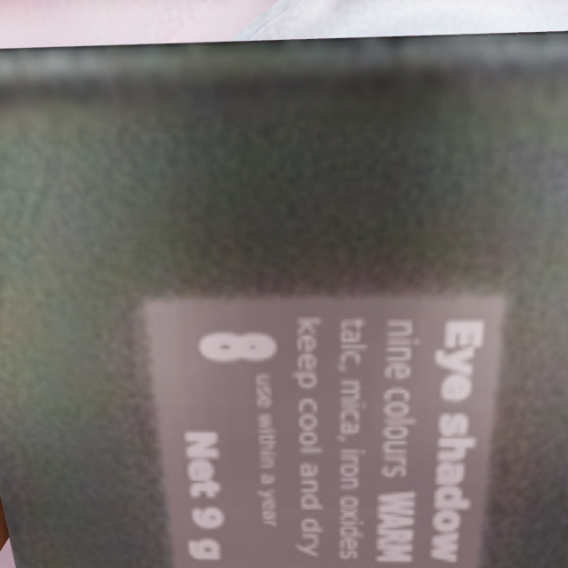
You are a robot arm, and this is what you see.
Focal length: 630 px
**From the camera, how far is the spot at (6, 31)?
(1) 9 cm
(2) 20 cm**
1

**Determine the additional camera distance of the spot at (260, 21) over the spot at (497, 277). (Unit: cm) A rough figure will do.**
3 cm

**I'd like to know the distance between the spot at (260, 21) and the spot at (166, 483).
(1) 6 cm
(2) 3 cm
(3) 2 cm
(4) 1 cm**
1

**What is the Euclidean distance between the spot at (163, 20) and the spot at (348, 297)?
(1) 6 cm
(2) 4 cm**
1

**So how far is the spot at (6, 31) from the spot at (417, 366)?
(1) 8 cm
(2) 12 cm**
1

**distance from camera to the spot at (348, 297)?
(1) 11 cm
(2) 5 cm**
2

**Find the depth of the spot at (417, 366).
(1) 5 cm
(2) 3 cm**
1

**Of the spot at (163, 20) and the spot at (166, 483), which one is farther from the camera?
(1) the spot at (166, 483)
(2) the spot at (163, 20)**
2

